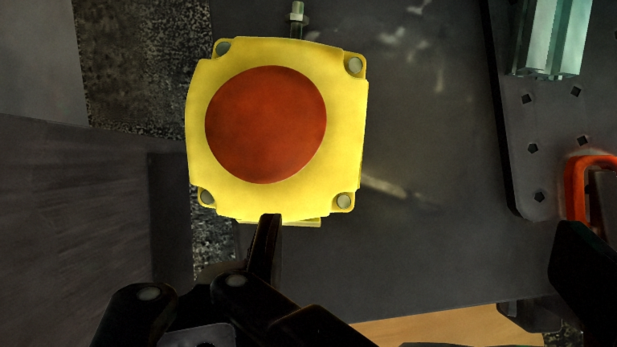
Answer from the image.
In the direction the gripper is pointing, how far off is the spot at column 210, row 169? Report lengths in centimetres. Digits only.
2.6
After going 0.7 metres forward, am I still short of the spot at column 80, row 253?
no
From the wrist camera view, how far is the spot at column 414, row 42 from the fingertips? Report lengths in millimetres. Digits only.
132
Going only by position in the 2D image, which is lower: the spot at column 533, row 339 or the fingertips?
the spot at column 533, row 339
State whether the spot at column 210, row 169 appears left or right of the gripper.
left
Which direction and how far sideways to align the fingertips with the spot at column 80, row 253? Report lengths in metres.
left 0.275
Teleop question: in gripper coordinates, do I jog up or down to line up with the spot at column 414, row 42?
up
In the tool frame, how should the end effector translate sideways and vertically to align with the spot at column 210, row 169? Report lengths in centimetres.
left 7.3 and up 1.0
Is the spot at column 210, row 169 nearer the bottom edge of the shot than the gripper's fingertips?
no
